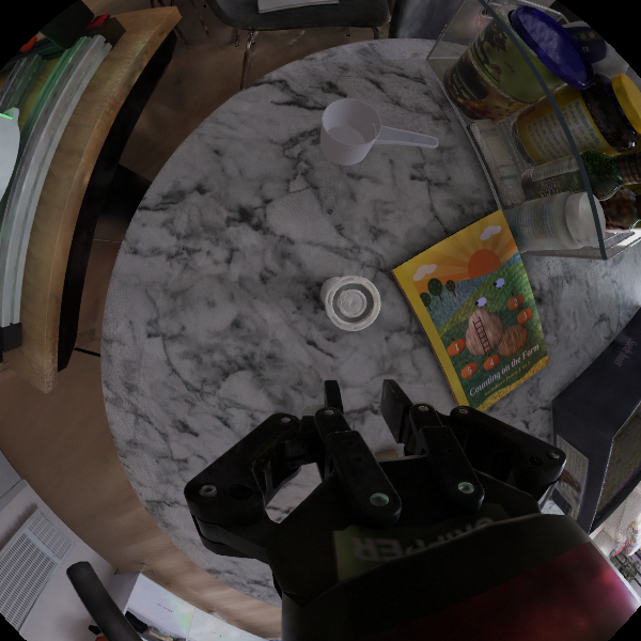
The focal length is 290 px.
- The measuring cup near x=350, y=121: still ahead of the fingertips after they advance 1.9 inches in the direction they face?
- yes
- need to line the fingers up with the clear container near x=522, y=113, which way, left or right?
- right
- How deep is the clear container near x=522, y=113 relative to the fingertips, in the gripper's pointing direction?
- 0.7 inches
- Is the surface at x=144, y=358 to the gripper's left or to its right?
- left
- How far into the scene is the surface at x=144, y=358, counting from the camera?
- 10.2 inches
